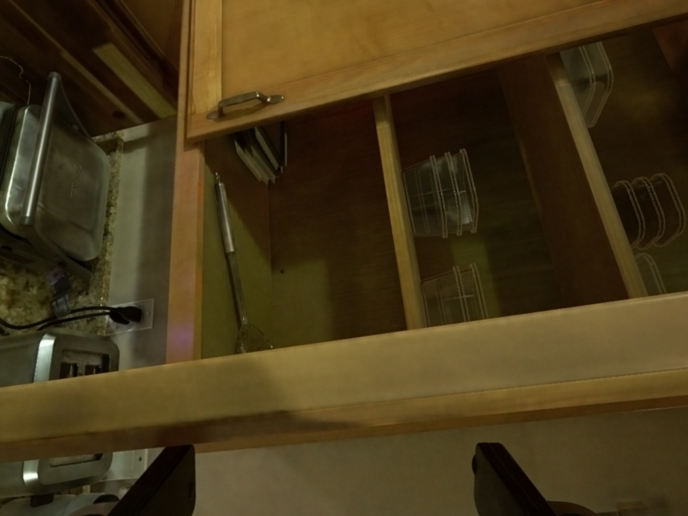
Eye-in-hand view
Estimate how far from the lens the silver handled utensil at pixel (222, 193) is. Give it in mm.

It's 728 millimeters away.

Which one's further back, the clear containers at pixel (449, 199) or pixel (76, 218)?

Pixel (76, 218) is farther.

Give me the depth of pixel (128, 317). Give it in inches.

It's about 37.0 inches away.

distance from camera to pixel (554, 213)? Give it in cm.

Maybe 73.7 centimeters.

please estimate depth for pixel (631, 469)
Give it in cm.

Maybe 68.0 centimeters.

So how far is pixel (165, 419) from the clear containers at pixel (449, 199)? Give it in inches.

I'd say 24.2 inches.

